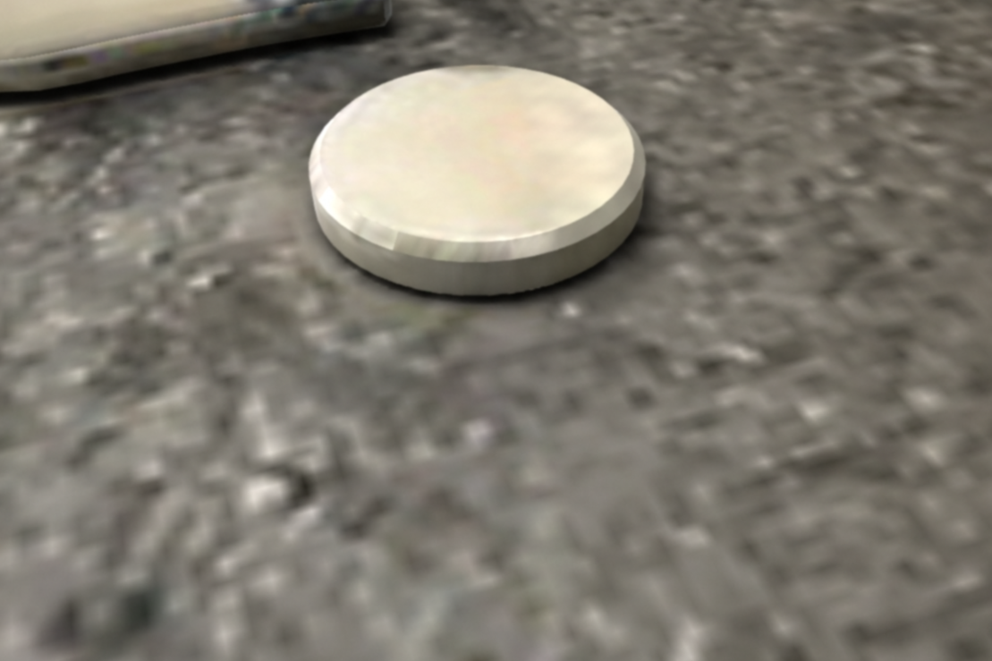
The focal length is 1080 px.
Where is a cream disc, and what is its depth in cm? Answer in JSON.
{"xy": [424, 196], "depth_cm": 16.0}
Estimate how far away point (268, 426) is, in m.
0.141
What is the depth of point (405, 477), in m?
0.135
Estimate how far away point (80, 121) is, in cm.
19.2
